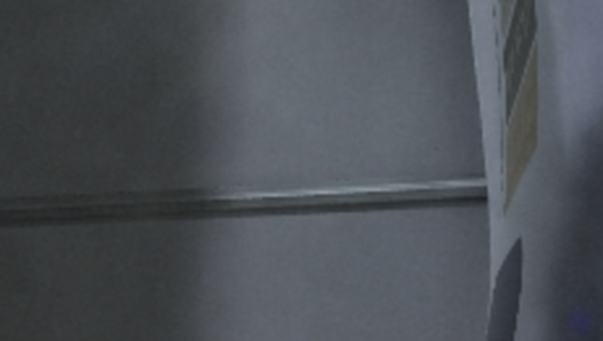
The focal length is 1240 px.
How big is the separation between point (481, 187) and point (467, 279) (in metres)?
0.02

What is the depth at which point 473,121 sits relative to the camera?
238 millimetres

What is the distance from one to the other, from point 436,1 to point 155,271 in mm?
78

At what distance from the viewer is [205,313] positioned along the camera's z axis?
0.25 meters

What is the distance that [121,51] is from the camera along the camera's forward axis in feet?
0.88

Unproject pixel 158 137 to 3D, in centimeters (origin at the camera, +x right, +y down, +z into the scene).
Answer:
(-2.9, -0.7, 26.1)

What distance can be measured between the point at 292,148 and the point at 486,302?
0.167ft

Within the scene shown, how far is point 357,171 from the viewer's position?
24.4cm

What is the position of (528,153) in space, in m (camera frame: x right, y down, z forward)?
(0.027, -0.002, 0.146)

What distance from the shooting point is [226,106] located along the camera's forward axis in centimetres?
25.7

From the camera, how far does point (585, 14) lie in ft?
0.38

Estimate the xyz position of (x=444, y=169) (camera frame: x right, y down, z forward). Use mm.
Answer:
(27, 0, 238)

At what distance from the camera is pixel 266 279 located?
245 millimetres

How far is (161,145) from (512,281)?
12.8 centimetres

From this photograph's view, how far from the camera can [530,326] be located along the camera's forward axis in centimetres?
12.6

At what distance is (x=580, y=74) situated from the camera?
11.6cm
